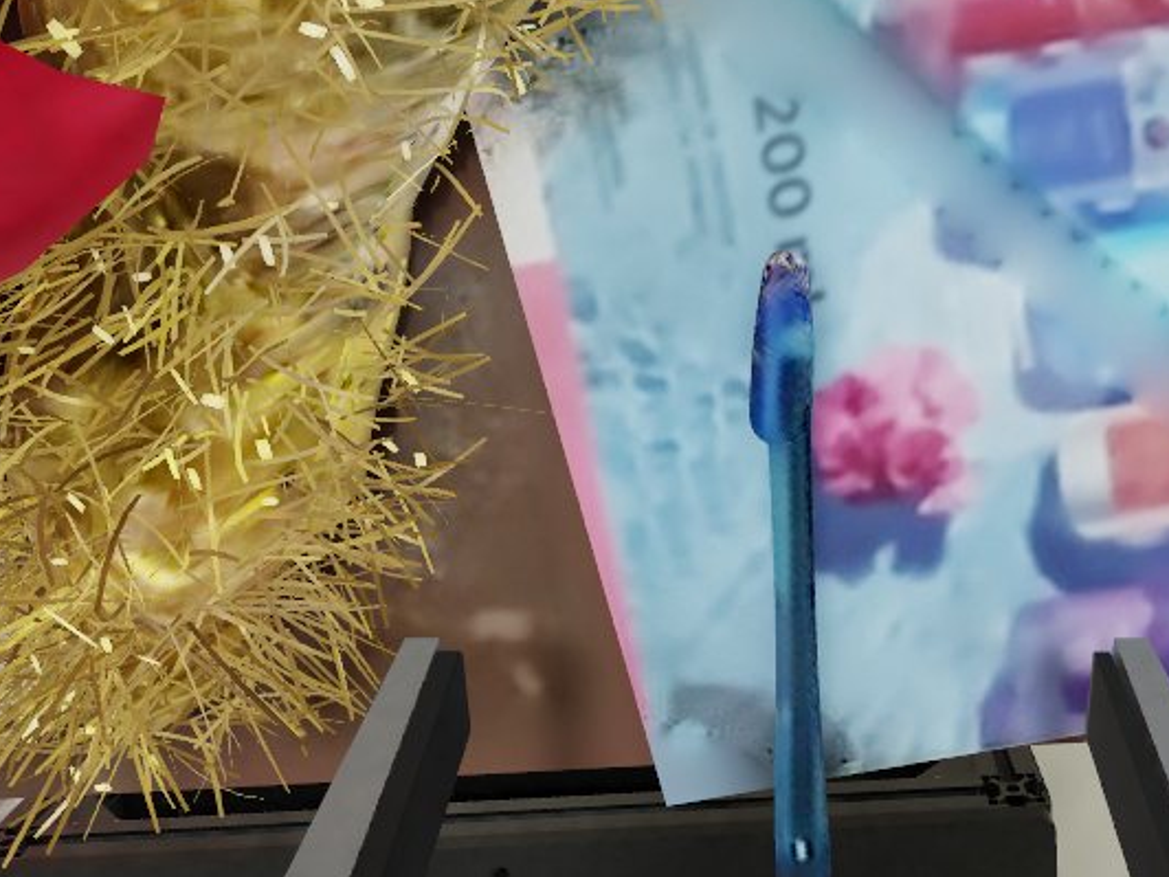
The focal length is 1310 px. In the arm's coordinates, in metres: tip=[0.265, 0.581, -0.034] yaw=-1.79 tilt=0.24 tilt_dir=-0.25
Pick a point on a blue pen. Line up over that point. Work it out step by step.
Blue pen: at (772, 379)
Spot straight below the gripper: (773, 515)
Gap right in the picture: about 0.000 m
Gap up in the picture: about 0.024 m
Picture right, in the arm's axes = (cos(yaw), sin(yaw)) = (cos(-1.79), sin(-1.79)) = (-0.217, -0.976)
Picture up, in the arm's axes = (-sin(yaw), cos(yaw)) = (0.976, -0.217)
Move = gap right * picture right + gap up * picture up = 0.000 * (-0.217, -0.976) + 0.024 * (0.976, -0.217) = (0.023, -0.005) m
New position = tip + move = (0.265, 0.581) + (0.023, -0.005) = (0.288, 0.576) m
Distance to move = sqrt(0.023^2 + (-0.005)^2) = 0.024 m
Lined up before the move (within 0.02 m)? 0.024 >= 0.02, so no
